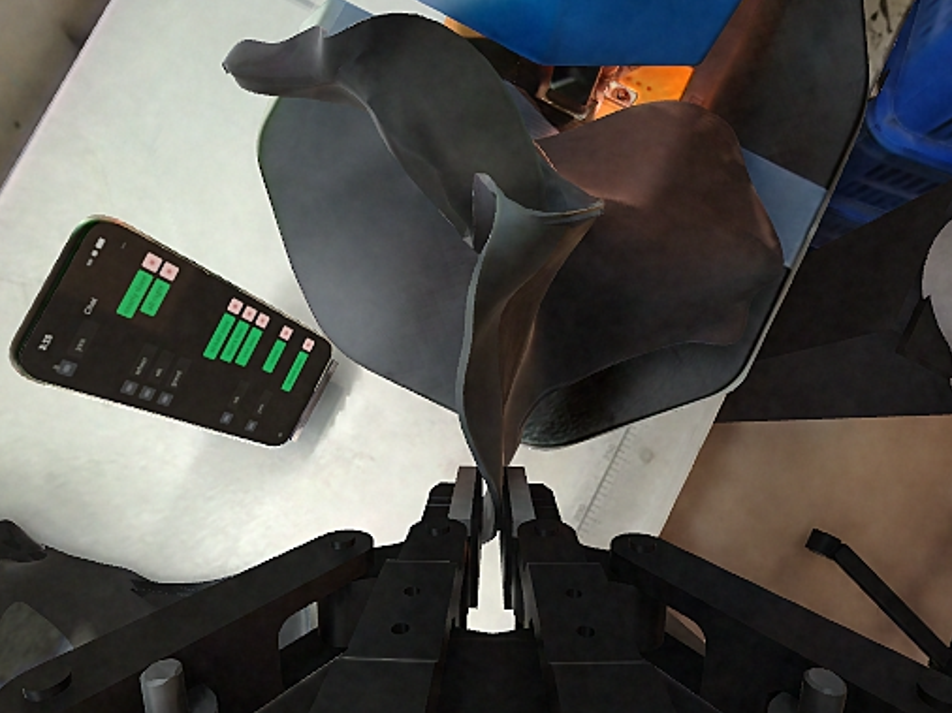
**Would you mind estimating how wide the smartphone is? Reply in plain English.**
I'd put it at 8.0cm.

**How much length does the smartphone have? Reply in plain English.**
Best guess, 15.5cm.

